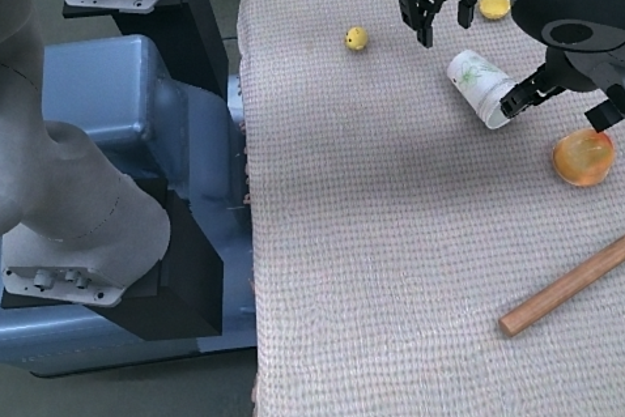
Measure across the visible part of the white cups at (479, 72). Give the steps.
Actual size ≈ 5.8 cm
Opposite edges: (460, 92), (490, 62)
Size in pixels = √((490 − 460)² + (92 − 62)²) = 42 px
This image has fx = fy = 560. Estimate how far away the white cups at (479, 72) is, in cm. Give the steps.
Distance from the camera = focal length × actual size / size in pixels = 560 × 5.8 / 42 = 77.3 cm
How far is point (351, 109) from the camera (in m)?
0.841
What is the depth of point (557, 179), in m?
0.770
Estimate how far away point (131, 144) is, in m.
0.823
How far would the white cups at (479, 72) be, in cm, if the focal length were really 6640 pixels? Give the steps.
Distance from the camera = focal length × actual size / size in pixels = 6640 × 5.8 / 42 = 917.0 cm
